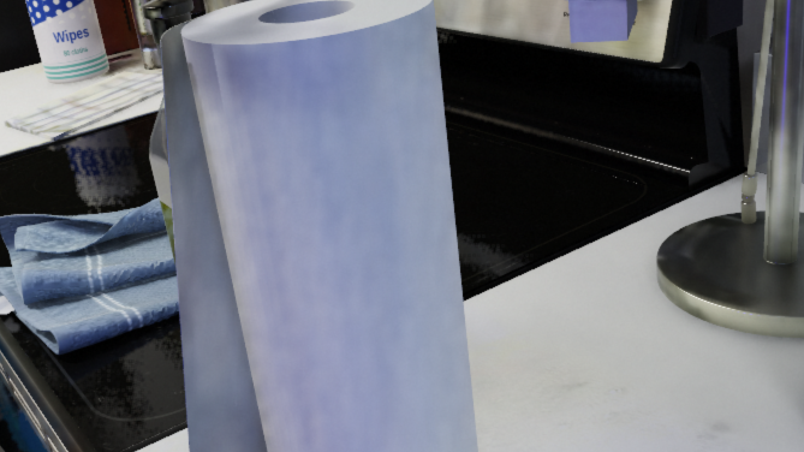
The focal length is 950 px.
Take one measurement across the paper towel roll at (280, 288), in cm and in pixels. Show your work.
Real size ≈ 12.8 cm
Endpoints: (178, 296), (460, 275)
Apparent size = √((460 - 178)² + (296 - 275)²) = 283 px
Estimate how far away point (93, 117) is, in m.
1.35
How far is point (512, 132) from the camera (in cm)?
103.8
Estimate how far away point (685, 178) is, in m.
0.85
